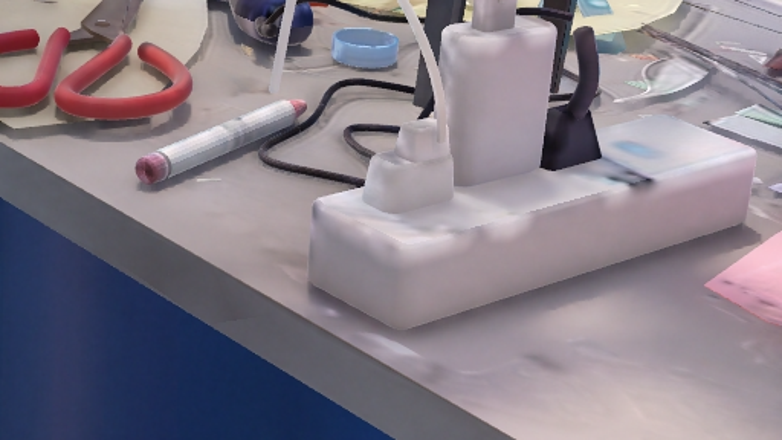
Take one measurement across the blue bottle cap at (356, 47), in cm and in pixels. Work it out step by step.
Physical size ≈ 3.2 cm
Edges: (331, 47), (398, 47)
Size in pixels = 398 − 331 = 67 px
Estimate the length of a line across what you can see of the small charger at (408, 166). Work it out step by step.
Physical size ≈ 3.1 cm
Edges: (368, 172), (452, 160)
Size in pixels = √((452 − 368)² + (172 − 160)²) = 85 px
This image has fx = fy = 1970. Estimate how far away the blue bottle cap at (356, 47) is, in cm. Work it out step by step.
Depth = focal length × physical size / size in pixels = 1970 × 3.2 / 67 = 94.1 cm
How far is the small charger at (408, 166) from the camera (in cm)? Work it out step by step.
Depth = focal length × physical size / size in pixels = 1970 × 3.1 / 85 = 71.8 cm
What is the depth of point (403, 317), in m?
0.672
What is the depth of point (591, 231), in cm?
72.8
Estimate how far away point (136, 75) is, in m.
0.892
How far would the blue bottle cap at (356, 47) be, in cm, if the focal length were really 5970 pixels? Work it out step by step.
Depth = focal length × physical size / size in pixels = 5970 × 3.2 / 67 = 285.1 cm
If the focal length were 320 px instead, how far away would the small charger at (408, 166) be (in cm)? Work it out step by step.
Depth = focal length × physical size / size in pixels = 320 × 3.1 / 85 = 11.7 cm
